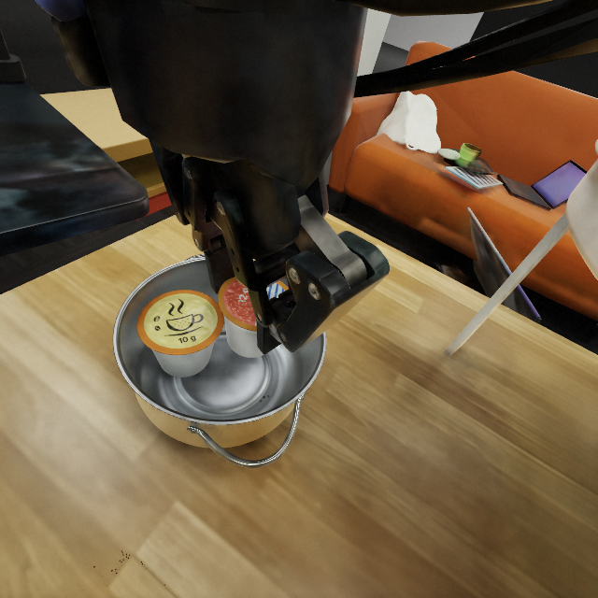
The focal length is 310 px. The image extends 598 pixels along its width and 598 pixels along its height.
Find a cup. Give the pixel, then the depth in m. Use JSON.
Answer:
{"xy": [198, 320], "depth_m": 0.194}

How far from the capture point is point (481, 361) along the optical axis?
288mm

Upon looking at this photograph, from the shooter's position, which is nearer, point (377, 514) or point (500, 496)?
point (377, 514)

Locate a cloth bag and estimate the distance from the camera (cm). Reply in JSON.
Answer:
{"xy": [418, 130], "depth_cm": 166.3}

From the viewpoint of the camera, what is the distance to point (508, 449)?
0.23m

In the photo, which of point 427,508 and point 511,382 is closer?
point 427,508

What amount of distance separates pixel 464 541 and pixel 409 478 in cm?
4.2

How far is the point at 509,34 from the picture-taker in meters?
0.08

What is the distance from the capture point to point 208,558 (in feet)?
0.51

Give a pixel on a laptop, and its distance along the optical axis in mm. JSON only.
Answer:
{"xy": [546, 194], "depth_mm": 1565}

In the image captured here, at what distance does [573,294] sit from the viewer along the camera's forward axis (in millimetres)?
1412

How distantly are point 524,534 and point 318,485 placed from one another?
13.5 cm

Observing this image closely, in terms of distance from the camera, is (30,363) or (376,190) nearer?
(30,363)

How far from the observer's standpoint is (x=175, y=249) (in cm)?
29.8

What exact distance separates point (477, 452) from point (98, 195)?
0.41 metres

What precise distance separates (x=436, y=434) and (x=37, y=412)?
260 mm

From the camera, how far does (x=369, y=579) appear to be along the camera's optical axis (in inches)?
6.39

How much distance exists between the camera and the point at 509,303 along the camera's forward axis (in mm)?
1180

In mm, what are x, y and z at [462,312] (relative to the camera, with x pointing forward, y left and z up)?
(330, -174, -14)

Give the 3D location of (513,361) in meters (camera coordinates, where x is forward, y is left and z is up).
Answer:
(0.298, -0.206, -0.060)
